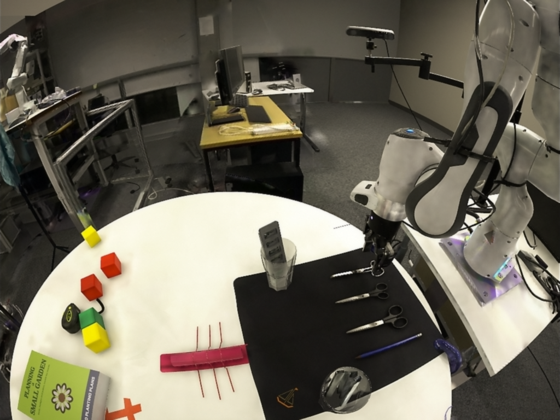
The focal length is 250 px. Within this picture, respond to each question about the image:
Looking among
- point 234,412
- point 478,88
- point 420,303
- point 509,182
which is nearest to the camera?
point 478,88

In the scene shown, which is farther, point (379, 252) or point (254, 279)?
point (254, 279)

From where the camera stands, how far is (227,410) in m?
0.35

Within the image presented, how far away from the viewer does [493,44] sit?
0.19 meters

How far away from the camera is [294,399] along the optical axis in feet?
1.22

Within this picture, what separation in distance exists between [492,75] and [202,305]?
2.317ft

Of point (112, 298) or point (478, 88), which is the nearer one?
point (478, 88)

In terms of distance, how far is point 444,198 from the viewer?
29.2 cm

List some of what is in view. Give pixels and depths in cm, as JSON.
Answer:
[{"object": "red cube", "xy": [110, 267], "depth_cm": 56.9}, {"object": "green book", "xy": [81, 386], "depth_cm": 29.8}, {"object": "mat", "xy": [301, 326], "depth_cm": 49.7}, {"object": "purple-blue curved tube", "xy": [453, 361], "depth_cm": 38.5}]

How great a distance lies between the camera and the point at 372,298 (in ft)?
1.79

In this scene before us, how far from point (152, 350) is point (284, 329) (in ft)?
1.00

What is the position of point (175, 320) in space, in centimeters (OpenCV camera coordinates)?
(-24.5, 25.9, 50.6)

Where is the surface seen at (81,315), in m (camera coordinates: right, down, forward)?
(-0.487, 0.260, 0.429)

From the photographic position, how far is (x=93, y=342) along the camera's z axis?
1.264 feet

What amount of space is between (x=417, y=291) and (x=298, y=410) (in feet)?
1.36

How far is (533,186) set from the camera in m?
0.61

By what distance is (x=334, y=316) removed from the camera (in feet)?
1.70

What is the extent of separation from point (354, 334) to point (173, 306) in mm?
430
